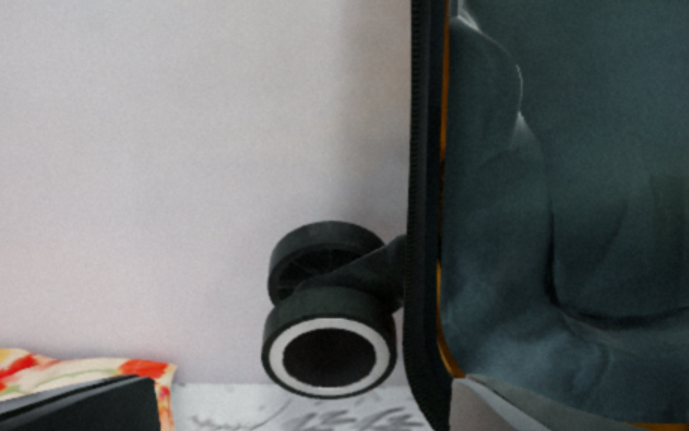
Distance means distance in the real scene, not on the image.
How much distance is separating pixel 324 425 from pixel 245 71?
0.614 ft

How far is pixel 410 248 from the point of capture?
24.9cm

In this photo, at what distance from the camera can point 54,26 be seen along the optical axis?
35.0cm

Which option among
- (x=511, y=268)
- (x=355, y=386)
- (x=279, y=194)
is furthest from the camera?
(x=279, y=194)

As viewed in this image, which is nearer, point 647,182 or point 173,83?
point 647,182

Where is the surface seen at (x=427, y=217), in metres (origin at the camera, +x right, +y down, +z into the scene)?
(0.024, 0.000, 0.255)

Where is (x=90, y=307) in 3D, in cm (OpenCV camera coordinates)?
(-12.4, 4.5, 42.9)

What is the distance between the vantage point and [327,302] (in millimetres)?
315

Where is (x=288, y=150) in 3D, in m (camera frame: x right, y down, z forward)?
(-0.024, -0.028, 0.384)

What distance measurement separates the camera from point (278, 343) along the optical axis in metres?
0.322

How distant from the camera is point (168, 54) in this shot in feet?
1.176

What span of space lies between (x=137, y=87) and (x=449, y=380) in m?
0.181

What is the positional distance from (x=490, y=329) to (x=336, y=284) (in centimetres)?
6.8

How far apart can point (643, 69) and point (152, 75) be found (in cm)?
19.4

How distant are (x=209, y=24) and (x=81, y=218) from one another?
0.369 ft

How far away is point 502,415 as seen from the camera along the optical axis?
0.076 m

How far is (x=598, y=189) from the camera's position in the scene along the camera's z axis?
0.296 metres

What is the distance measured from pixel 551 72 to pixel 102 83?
7.23 inches

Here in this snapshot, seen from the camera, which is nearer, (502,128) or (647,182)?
(502,128)

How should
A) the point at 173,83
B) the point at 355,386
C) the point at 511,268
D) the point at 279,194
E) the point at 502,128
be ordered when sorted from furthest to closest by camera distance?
1. the point at 279,194
2. the point at 173,83
3. the point at 355,386
4. the point at 511,268
5. the point at 502,128

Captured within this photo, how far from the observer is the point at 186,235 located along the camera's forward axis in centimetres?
40.7

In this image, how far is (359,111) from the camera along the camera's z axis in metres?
0.375

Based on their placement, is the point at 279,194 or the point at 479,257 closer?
the point at 479,257
